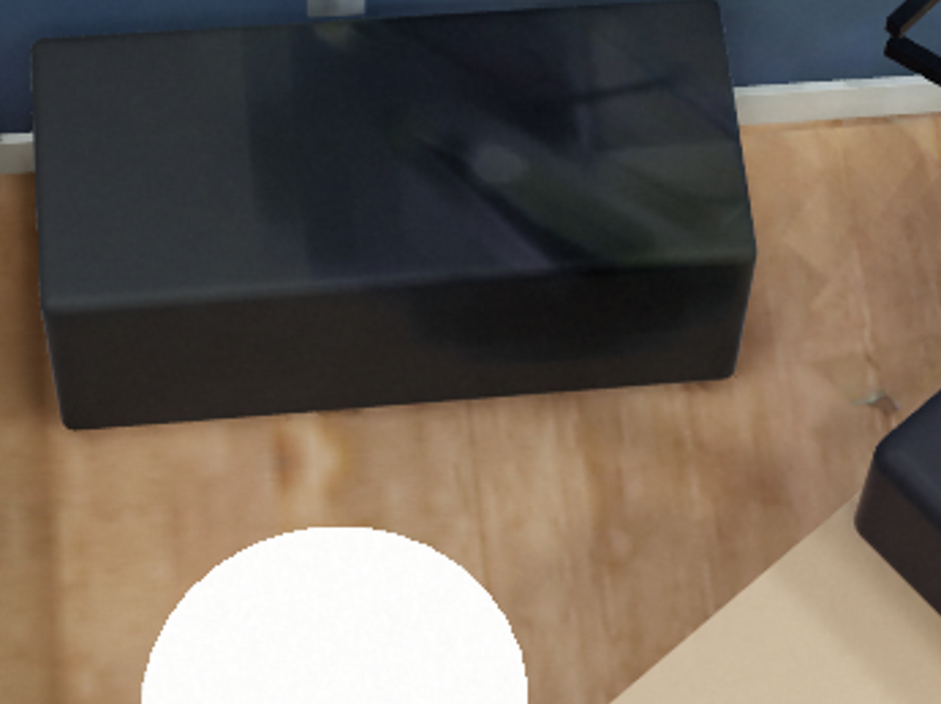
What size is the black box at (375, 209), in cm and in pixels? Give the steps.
True span: about 87.4 cm
Opposite edges: (38, 236), (747, 181)
Span in the image = sqrt((747 - 38)^2 + (236 - 181)^2) = 711 px
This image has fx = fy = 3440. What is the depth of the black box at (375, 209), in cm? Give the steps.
Distance from the camera = focal length * true span / span in the image = 3440 * 87.4 / 711 = 422.9 cm
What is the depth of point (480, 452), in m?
4.490
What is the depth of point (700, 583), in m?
4.436
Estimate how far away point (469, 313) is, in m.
4.302
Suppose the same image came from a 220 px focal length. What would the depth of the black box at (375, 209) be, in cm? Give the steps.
Distance from the camera = focal length * true span / span in the image = 220 * 87.4 / 711 = 27.0 cm
